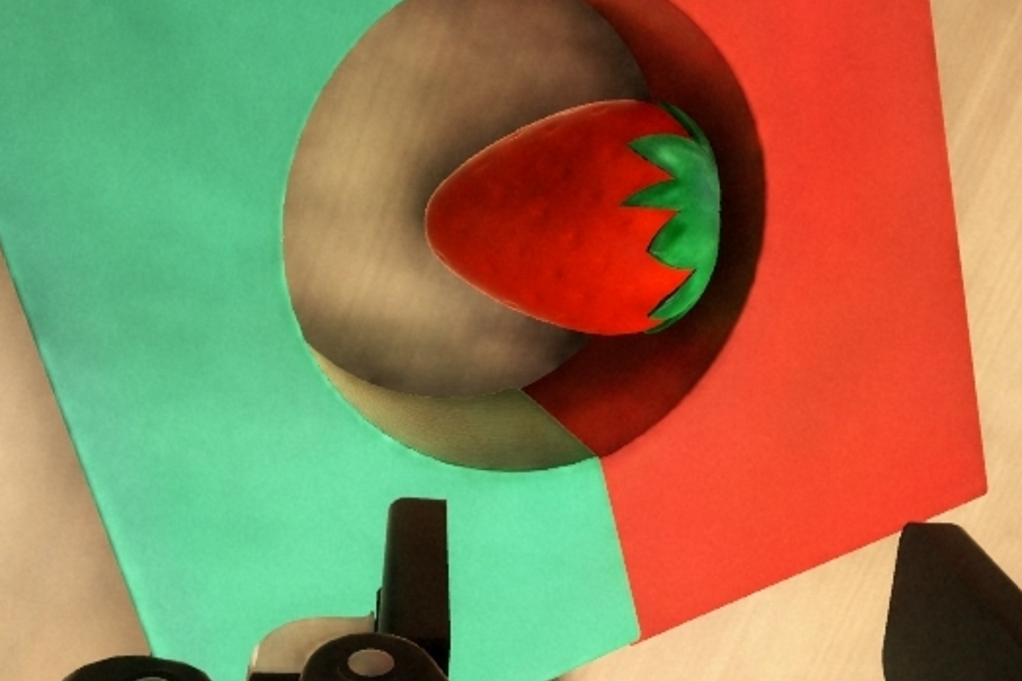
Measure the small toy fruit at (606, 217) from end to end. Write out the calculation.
Actual size ≈ 4.7 cm
Edge pixels: (425, 217), (719, 217)
Size in the image = 719 − 425 = 294 px
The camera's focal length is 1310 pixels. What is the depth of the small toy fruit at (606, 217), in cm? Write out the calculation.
Distance = focal length × actual size / size in the image = 1310 × 4.7 / 294 = 20.9 cm
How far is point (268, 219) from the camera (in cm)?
18.3
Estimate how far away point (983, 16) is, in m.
0.26
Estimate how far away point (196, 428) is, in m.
0.19
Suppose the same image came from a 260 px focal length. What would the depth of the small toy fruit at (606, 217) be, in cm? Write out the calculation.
Distance = focal length × actual size / size in the image = 260 × 4.7 / 294 = 4.2 cm
